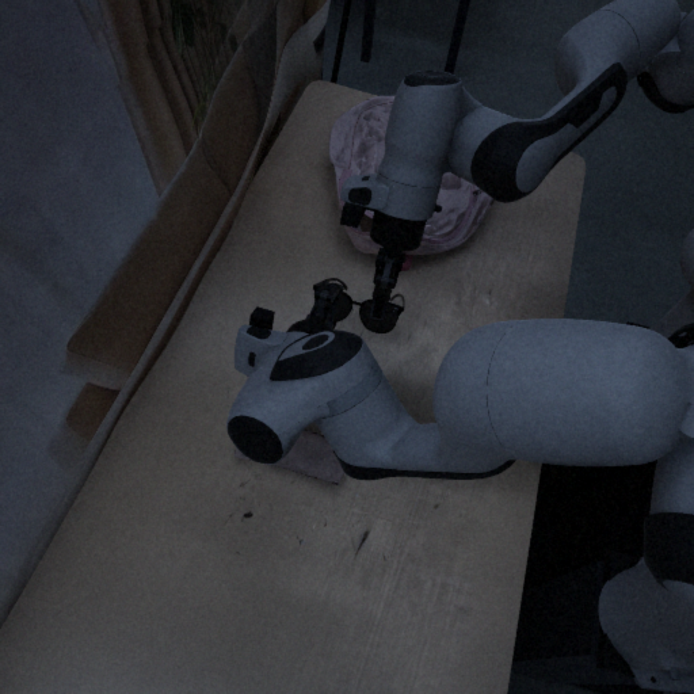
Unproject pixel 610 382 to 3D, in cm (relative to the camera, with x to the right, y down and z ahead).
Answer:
(16.3, 2.2, 36.8)

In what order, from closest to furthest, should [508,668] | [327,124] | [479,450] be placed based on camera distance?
[479,450]
[508,668]
[327,124]

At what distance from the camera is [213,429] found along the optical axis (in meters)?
1.02

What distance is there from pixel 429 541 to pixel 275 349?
434 mm

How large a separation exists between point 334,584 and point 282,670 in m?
0.14

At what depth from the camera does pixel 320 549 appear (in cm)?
93.6

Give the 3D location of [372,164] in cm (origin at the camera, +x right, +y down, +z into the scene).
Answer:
(5.3, -38.7, 126.4)

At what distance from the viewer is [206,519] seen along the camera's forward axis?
94.9 centimetres

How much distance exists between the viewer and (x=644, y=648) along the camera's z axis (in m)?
0.82

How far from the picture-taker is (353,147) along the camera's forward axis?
131.3 cm

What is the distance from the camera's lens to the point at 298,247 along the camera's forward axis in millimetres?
1225

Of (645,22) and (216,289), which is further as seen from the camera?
(216,289)

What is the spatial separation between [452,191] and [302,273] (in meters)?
0.37

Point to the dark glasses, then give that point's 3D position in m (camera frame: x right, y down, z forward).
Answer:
(340, 315), at (-0.010, -0.050, 0.932)

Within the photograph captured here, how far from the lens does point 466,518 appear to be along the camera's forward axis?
97.3cm

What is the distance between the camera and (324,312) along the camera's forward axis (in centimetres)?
82.4

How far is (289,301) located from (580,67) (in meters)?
0.63

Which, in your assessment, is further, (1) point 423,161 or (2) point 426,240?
(2) point 426,240
